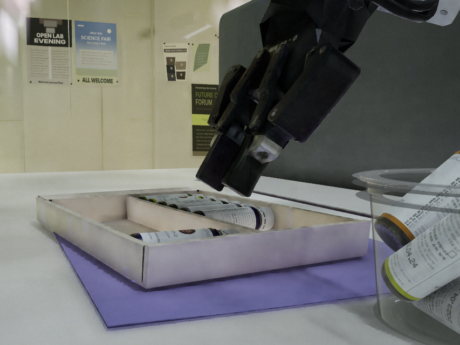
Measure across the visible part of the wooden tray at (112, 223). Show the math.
Real size: about 22.6 cm
Edges: (71, 243), (370, 226)
Size in pixels = sqrt((370 - 71)^2 + (243 - 226)^2) = 299 px
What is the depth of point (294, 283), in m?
0.327
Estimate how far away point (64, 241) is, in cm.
45.2
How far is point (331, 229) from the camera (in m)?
0.371
